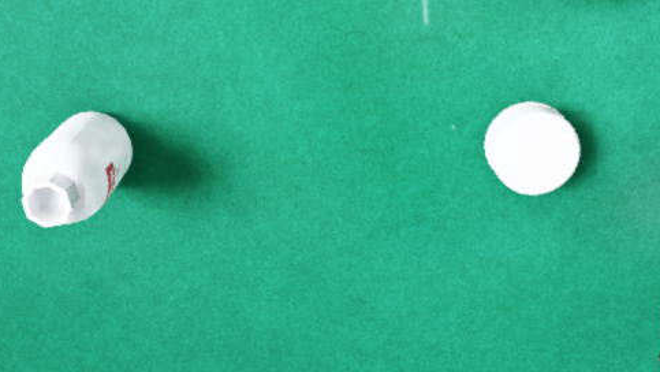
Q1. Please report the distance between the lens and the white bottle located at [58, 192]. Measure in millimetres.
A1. 244

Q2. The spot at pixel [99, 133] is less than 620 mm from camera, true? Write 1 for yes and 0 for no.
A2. 1

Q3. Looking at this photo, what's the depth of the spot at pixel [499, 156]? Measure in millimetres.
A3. 279

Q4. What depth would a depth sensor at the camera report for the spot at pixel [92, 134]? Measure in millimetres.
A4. 262

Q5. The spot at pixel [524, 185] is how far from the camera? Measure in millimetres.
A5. 283

